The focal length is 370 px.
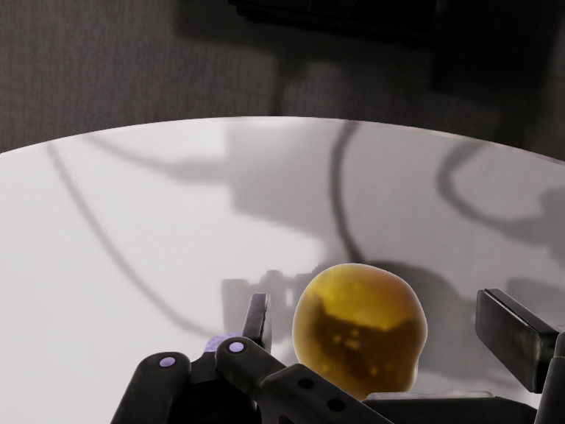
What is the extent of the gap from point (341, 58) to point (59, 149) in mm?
806

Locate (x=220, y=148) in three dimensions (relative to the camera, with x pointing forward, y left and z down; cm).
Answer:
(18.0, 3.0, -3.1)

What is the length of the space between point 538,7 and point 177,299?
3.421 feet

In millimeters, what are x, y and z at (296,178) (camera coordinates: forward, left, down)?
(182, -7, -17)

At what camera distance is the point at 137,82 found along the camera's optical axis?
89.4 centimetres

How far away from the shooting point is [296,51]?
2.857ft

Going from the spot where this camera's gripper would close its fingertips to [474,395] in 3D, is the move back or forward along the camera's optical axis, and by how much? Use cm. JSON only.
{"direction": "back", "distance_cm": 7.6}

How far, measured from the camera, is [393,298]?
0.479ft

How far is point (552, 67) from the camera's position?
0.862m

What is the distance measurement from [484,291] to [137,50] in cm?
94.8

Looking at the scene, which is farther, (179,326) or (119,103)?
(119,103)

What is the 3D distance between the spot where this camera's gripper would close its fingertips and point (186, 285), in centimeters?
9.3

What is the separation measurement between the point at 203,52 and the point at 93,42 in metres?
0.266

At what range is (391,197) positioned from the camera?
7.20 inches

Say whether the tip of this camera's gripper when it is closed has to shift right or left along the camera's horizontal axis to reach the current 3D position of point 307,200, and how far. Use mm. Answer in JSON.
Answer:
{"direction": "left", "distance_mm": 25}

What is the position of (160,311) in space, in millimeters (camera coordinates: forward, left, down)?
(196, 65, 53)

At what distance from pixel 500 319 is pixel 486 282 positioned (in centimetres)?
6.4

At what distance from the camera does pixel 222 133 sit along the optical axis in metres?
0.179

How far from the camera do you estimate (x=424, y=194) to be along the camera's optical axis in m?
0.182

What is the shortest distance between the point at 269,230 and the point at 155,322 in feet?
0.263

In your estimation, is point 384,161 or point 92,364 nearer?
point 384,161

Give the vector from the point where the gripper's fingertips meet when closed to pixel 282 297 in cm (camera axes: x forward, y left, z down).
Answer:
(3.0, 3.7, 0.7)

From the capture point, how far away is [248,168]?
7.14 inches

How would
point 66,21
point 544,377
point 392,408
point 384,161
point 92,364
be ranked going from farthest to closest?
point 66,21 > point 92,364 > point 384,161 > point 544,377 > point 392,408

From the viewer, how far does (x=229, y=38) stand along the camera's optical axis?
0.869 m

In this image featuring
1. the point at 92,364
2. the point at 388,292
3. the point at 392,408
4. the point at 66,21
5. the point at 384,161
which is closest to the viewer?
the point at 392,408
